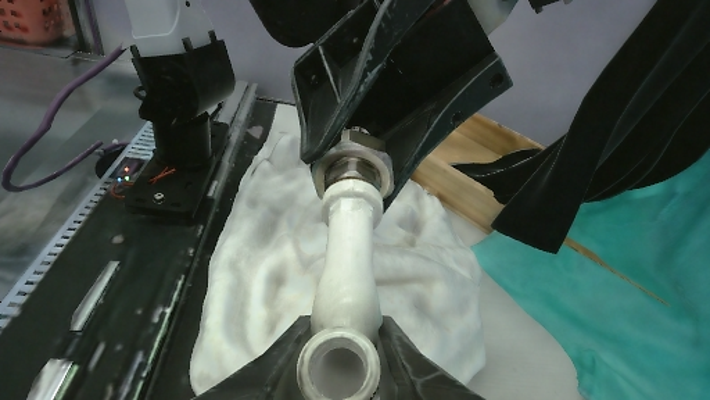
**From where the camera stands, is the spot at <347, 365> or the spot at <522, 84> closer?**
The spot at <347, 365>.

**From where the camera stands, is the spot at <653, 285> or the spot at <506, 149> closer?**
The spot at <653, 285>.

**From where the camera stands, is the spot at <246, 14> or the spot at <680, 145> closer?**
The spot at <680, 145>.

